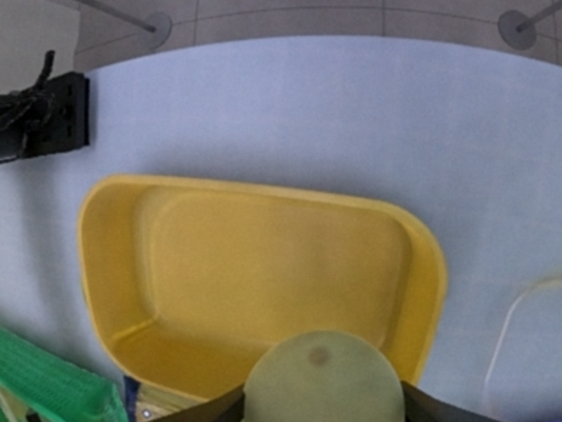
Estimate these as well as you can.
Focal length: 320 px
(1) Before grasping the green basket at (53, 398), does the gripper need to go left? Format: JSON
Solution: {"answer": true}
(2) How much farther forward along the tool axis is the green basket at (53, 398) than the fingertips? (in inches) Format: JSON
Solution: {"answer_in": 2.8}
